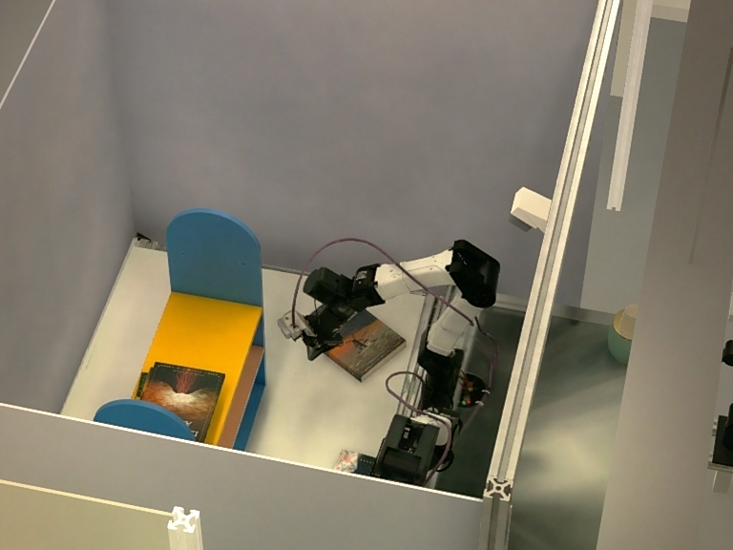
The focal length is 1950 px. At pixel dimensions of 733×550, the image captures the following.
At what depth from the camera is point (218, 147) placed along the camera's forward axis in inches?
172.66

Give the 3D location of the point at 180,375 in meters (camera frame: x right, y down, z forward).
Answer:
(-0.374, 0.203, 3.932)

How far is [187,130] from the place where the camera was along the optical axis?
14.324ft

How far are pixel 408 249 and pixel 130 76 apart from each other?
0.753 metres

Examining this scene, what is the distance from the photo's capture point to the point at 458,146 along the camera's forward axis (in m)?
4.214

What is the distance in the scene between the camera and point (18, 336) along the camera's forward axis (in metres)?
3.938

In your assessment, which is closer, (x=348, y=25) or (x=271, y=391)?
(x=348, y=25)

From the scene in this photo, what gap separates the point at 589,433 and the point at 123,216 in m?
1.196

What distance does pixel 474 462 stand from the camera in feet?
13.801

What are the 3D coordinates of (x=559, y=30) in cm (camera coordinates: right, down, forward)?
(38.7, -49.1, 390.6)

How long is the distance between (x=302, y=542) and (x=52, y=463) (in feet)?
1.425

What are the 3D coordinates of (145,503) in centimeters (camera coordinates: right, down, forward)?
(-37.0, 38.3, 326.4)

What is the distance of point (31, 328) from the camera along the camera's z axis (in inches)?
157.86

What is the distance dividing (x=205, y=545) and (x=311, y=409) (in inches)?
39.71

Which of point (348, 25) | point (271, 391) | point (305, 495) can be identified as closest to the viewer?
point (305, 495)

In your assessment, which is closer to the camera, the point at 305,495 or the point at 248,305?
the point at 305,495

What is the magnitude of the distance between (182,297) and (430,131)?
25.22 inches

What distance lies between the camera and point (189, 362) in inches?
158.65

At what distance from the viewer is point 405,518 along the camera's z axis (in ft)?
10.215

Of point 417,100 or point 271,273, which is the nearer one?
point 417,100

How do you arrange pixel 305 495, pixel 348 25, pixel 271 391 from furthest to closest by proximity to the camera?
pixel 271 391
pixel 348 25
pixel 305 495

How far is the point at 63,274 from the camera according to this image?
416.5 cm

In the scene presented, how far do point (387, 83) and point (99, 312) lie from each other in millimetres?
902
